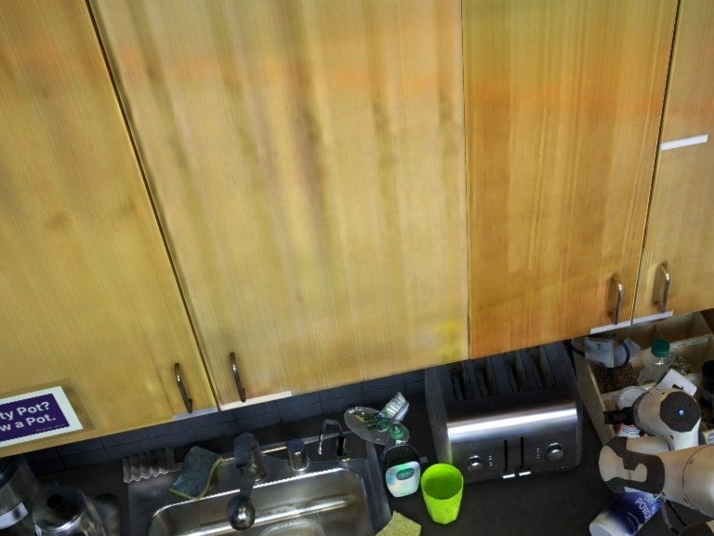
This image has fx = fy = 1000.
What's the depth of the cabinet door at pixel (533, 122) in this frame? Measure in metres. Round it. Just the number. 1.5
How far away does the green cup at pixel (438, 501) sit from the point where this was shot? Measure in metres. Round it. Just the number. 2.0
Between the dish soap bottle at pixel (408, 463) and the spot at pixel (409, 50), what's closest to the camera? spot at pixel (409, 50)
